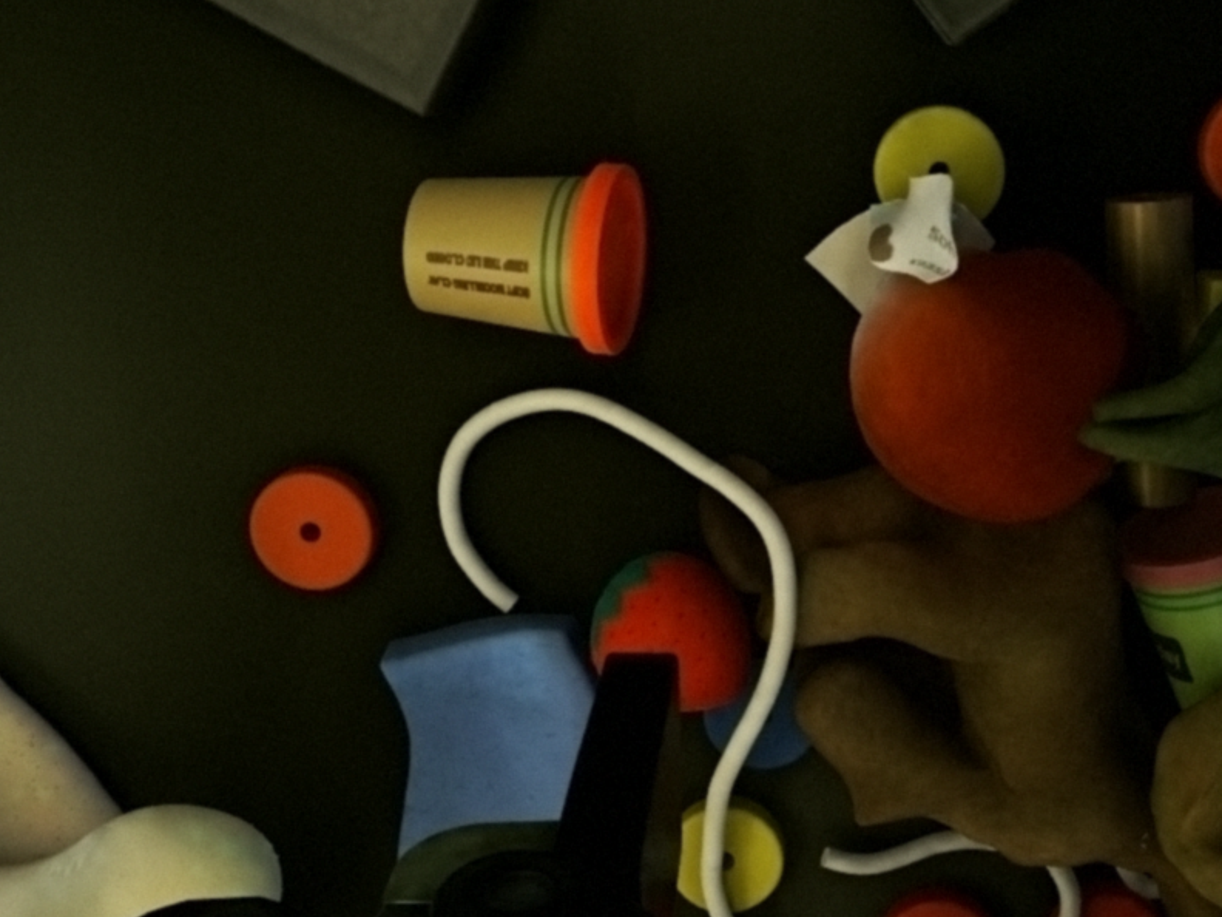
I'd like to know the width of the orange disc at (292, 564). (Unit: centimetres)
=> 3.7 centimeters
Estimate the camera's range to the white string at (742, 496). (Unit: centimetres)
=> 47.7 centimeters
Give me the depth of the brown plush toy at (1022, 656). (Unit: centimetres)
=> 46.2 centimeters
